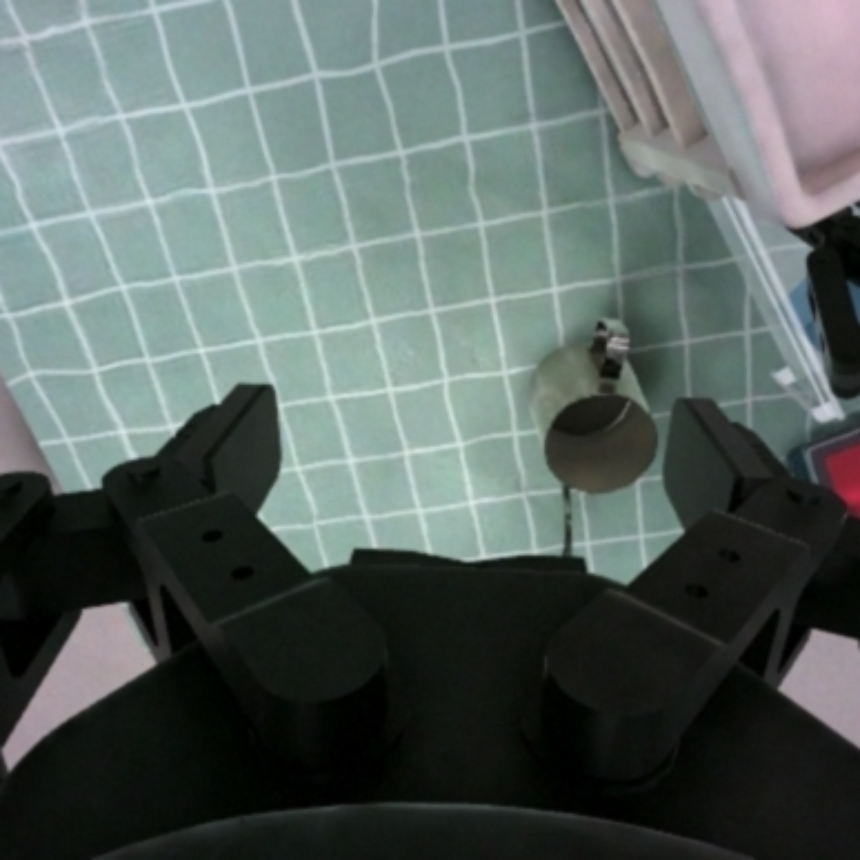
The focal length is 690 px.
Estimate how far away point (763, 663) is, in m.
0.088
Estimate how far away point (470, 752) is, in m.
0.063
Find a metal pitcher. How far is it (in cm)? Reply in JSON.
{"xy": [598, 385], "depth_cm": 37.8}
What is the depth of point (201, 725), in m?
0.065
